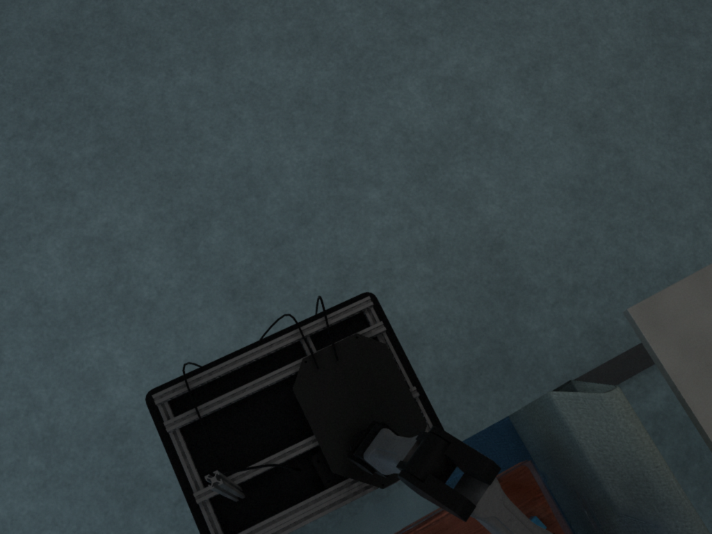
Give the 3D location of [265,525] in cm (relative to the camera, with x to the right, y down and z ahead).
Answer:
(-16.6, 47.2, 153.3)

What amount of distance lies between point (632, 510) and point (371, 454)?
20.48 inches

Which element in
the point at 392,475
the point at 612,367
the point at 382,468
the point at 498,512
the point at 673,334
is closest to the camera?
the point at 498,512

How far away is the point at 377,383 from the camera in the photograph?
1598 mm

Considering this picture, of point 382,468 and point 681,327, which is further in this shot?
point 681,327

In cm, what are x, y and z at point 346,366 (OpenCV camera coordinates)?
(-1.8, 19.0, 160.2)

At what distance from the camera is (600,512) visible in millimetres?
1626

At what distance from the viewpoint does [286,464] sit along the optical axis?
1601 mm

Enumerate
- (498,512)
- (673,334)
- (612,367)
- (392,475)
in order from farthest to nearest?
(612,367)
(673,334)
(392,475)
(498,512)

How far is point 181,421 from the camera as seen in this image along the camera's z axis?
5.190 feet

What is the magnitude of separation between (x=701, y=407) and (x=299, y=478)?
0.802 m

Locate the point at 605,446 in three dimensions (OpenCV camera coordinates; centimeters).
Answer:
(46.6, 33.5, 156.9)

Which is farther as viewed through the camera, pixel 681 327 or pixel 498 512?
pixel 681 327

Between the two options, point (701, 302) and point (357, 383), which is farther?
point (701, 302)

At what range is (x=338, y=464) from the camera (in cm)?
154.7

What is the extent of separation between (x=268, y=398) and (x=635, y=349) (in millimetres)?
1231

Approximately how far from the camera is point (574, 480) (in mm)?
1670

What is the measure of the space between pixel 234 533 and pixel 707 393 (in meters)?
0.960

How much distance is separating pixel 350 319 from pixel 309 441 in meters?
0.262

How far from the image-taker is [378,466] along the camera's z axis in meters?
1.420

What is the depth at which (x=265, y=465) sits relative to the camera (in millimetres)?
1233

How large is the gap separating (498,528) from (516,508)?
0.040 metres

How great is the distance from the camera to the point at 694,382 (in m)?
1.670
